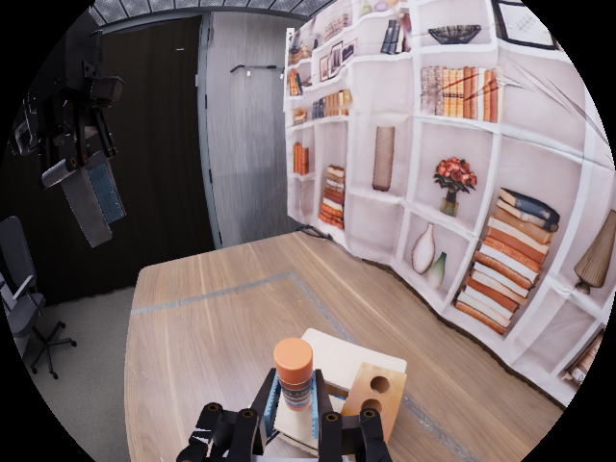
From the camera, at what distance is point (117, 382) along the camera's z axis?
0.76m

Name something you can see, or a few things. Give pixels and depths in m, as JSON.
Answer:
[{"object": "orange glue stick", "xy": [295, 402], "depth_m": 0.144}]

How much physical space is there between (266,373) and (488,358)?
459mm

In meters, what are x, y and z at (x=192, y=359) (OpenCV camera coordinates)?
(-0.221, 0.247, 0.323)

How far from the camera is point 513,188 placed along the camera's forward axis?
235 mm

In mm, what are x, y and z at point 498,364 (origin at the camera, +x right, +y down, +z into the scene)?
(402, 282, 266)

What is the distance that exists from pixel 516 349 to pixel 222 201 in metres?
2.05

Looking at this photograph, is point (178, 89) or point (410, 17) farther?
point (178, 89)

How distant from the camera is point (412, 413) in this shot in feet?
0.77

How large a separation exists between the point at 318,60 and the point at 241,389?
0.92 metres

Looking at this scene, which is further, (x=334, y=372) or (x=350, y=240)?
(x=350, y=240)

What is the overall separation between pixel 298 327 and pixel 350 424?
35.5 centimetres

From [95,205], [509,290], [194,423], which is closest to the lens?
[95,205]

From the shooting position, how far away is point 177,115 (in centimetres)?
129.0

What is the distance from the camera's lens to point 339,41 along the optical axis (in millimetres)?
475

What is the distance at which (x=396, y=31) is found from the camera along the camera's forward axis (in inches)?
12.67

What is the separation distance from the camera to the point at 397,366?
8.85 inches

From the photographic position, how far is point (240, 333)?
395 millimetres
